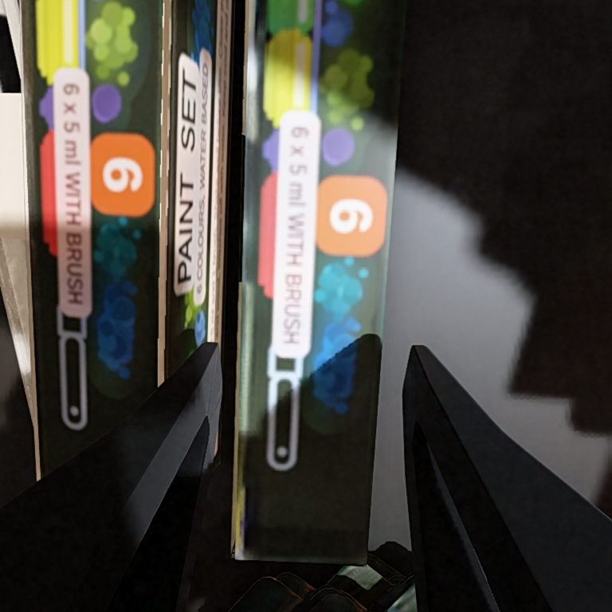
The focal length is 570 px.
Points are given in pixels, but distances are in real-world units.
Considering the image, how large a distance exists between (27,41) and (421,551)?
12.9cm

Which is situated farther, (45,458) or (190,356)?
(45,458)

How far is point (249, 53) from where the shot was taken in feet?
0.40

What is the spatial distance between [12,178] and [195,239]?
43mm

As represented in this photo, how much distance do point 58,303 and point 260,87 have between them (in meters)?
0.07

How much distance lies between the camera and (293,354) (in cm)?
13.2

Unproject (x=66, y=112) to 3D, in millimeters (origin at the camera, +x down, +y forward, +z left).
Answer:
(-42, 122, 52)

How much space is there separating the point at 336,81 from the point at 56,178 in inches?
2.58

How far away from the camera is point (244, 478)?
0.451 feet

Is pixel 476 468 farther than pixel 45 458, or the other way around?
pixel 45 458

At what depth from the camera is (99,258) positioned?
127 mm

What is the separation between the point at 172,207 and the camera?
12.5 cm

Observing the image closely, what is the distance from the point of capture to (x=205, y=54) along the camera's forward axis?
13.6cm

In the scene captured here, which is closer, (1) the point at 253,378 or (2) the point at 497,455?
(2) the point at 497,455

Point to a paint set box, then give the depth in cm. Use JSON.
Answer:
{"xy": [342, 123], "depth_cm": 12.3}

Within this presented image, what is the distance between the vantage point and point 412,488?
10.4cm

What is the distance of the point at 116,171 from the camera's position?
0.401 ft

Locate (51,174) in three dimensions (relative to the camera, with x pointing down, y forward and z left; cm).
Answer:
(-2.9, 12.6, 5.7)
